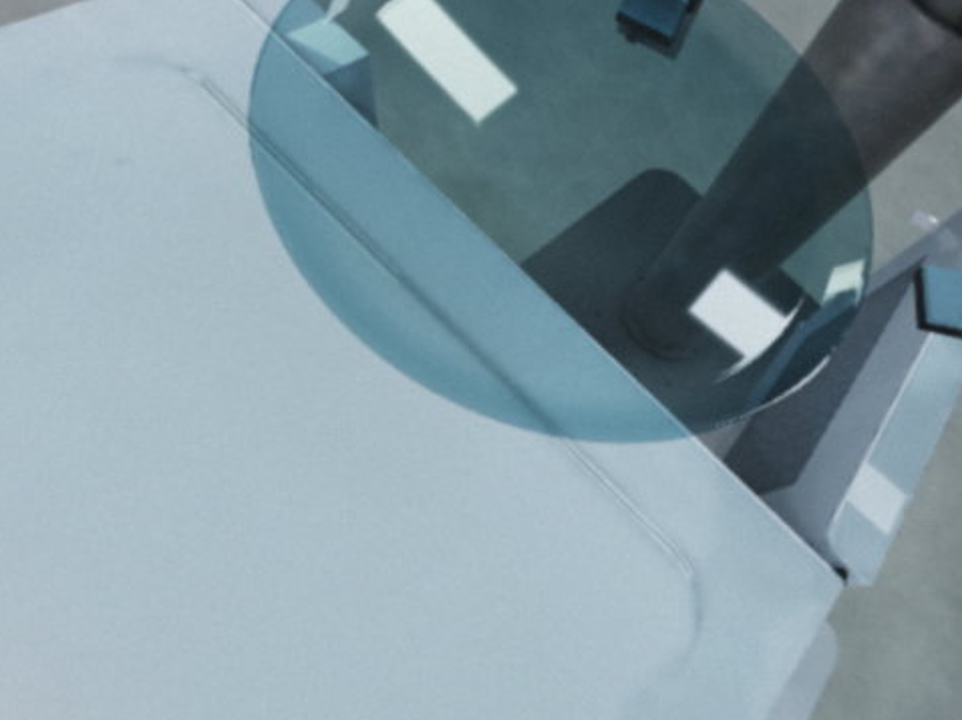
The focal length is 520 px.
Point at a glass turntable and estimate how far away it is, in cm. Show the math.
Pixel: (588, 236)
Opposite edges: (259, 187), (866, 187)
Apparent span = 866 - 259 = 607 px
True span ~ 24.4 cm
Depth = focal length * true span / apparent span = 520 * 24.4 / 607 = 20.9 cm
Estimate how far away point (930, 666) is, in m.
1.36
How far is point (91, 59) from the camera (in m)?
0.23
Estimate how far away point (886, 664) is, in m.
1.34
